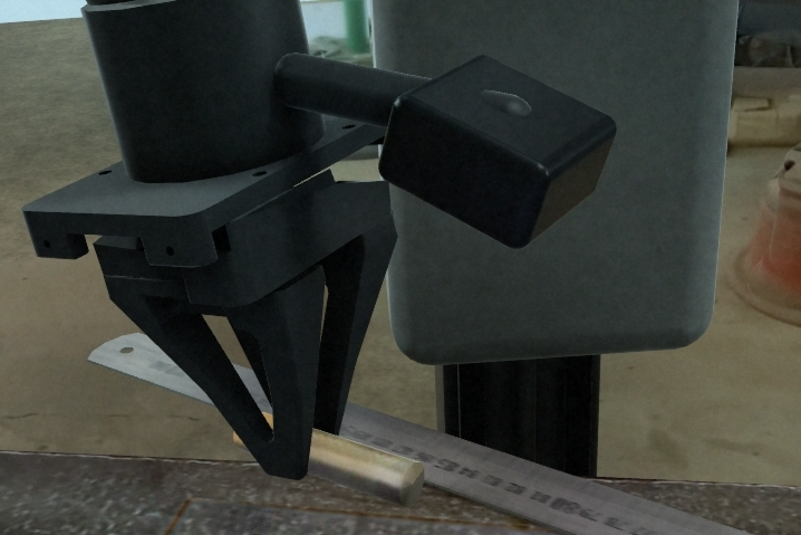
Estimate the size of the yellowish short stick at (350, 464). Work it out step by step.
Actual size ~ 3.6 cm
Opposite edges: (310, 451), (422, 487)
Size in the image = sqrt((422 - 310)**2 + (487 - 451)**2) = 118 px
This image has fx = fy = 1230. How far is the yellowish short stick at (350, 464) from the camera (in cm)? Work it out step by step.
Distance = focal length * actual size / size in the image = 1230 * 3.6 / 118 = 37.5 cm
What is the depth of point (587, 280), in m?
0.616
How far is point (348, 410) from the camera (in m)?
0.494
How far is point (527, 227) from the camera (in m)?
0.275
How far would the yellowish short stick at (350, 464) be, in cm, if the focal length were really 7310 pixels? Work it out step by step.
Distance = focal length * actual size / size in the image = 7310 * 3.6 / 118 = 223.0 cm
